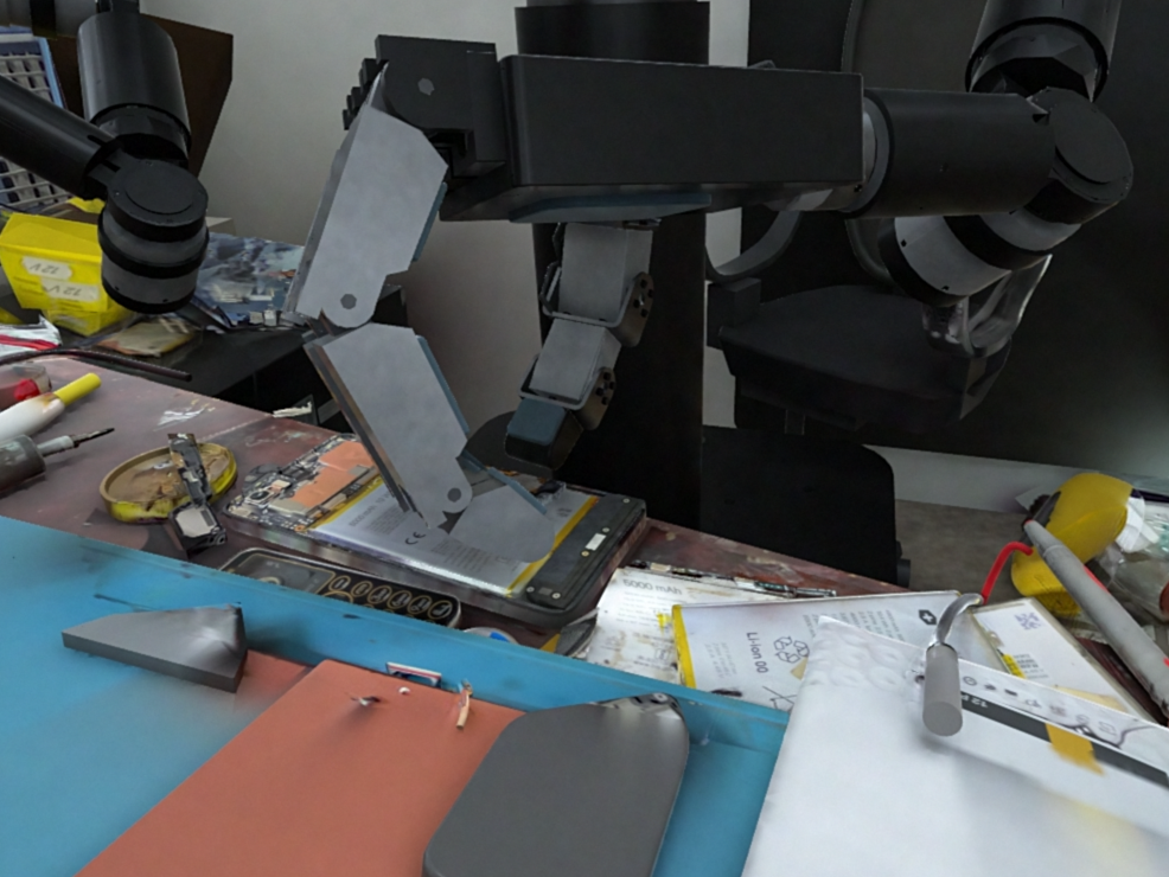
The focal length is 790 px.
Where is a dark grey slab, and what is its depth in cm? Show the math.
Position in the image: (541, 804)
Endpoints: (462, 789), (660, 851)
Apparent span = √((660 - 462)² + (851 - 789)²) = 207 px
Actual span ≈ 4.2 cm
Depth = focal length · actual span / apparent span = 790 · 4.2 / 207 = 16.0 cm
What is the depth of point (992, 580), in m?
0.336
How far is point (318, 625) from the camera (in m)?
0.237
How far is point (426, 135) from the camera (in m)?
0.214
